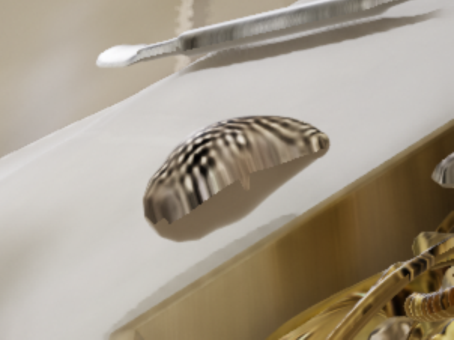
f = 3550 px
- the checkered curved earring at (217, 191) actual length: 1.1 in.
- the checkered curved earring at (217, 191) grip opening: 0.6 in.
